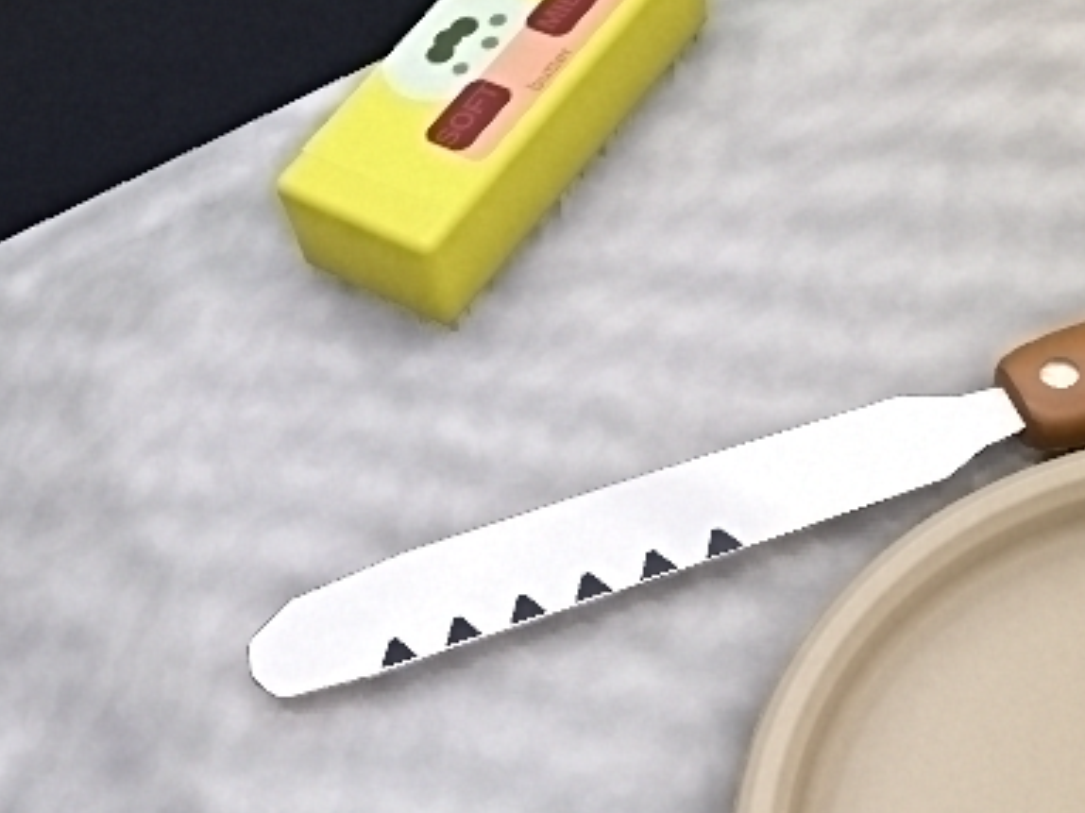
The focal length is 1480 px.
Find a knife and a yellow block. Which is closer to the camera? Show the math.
Knife: pixel (440, 584), depth ≈ 21.4 cm
Yellow block: pixel (446, 94), depth ≈ 24.1 cm
Depths: 21.4 < 24.1
Answer: knife
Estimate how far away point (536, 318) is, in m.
0.241
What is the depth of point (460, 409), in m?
0.236
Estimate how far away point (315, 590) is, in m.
0.218
